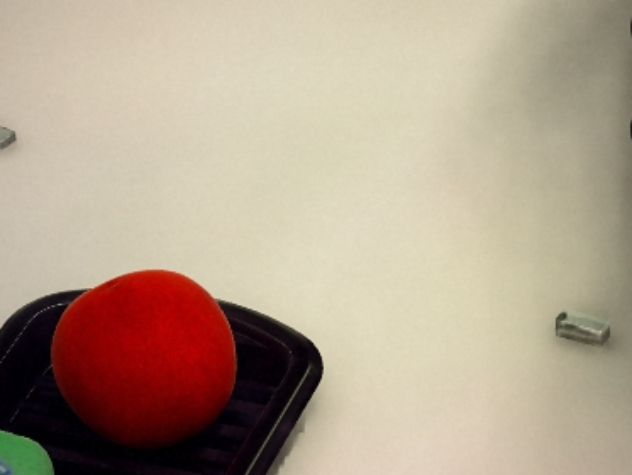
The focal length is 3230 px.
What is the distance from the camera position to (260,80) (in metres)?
1.688

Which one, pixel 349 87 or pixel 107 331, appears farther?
pixel 349 87

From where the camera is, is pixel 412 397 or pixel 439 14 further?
pixel 439 14

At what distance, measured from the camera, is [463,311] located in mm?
1517

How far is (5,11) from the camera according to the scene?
1762 millimetres

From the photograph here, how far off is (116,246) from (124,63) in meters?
0.164

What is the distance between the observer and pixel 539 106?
1650mm

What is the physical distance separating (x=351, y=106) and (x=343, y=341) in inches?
7.72

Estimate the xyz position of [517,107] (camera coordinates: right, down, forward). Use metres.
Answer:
(0.103, -0.066, 1.650)

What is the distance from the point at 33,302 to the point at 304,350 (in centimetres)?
13.4

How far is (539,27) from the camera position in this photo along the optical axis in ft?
5.608

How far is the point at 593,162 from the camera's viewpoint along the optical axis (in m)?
1.607

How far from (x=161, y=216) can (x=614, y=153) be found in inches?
8.96

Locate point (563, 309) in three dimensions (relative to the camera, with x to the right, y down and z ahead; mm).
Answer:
(114, 33, 1495)

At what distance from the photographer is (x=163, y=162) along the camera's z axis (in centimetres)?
163.5

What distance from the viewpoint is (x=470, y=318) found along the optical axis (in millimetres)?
1512

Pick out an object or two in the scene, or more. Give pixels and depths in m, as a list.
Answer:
- red plush toy [121,363]: 1.402 m

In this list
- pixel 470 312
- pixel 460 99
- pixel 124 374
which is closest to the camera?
pixel 124 374
